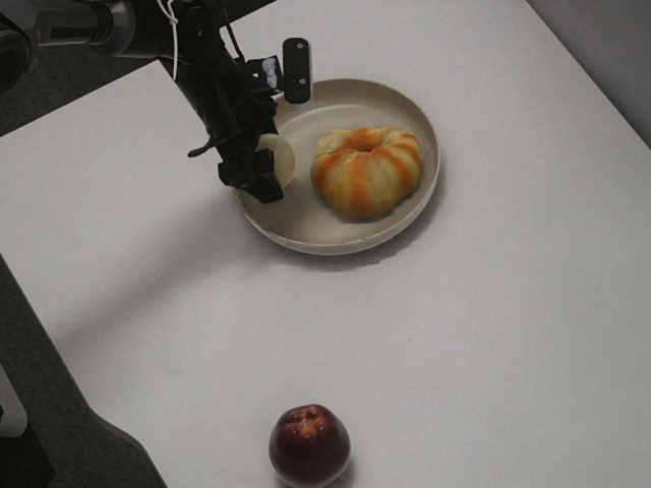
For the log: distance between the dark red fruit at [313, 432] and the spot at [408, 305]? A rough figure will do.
It's about 0.2m.
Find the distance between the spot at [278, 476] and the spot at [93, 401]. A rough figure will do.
0.2m or so.
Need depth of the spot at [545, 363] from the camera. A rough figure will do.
Somewhere near 2.2m.
